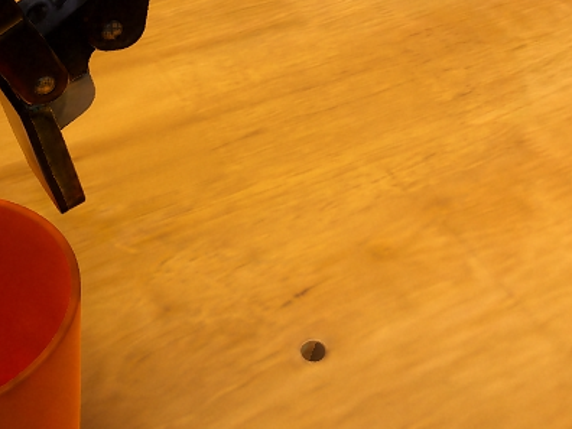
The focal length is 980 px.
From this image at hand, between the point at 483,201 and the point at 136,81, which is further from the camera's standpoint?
the point at 136,81

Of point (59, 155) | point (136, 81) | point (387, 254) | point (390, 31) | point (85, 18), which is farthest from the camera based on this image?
point (390, 31)

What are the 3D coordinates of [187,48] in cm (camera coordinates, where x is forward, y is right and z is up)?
(48.2, -4.8, 8.1)

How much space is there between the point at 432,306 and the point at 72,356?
0.496 feet

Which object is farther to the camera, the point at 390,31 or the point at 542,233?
the point at 390,31

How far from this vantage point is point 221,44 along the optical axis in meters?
0.485

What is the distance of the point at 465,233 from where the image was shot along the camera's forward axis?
0.400 m

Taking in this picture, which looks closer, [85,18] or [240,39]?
[85,18]

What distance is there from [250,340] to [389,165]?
0.363 feet

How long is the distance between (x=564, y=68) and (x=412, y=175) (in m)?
0.115

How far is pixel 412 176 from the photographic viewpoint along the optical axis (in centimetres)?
42.2

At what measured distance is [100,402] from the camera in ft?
1.125

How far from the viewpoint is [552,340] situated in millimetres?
362

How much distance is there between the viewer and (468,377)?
35.1 cm

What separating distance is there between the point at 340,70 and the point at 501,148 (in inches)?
3.53

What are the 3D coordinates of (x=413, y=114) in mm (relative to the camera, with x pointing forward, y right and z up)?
(451, 59, 46)

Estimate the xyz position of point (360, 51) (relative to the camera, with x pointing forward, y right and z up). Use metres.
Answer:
(0.484, 0.037, 0.081)

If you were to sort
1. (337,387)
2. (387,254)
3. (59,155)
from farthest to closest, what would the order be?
(387,254)
(337,387)
(59,155)

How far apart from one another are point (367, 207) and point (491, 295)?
0.066 metres

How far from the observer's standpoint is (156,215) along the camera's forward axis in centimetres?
40.4

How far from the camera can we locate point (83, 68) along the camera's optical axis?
228mm

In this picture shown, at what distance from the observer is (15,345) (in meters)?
0.328

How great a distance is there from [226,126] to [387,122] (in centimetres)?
7.4
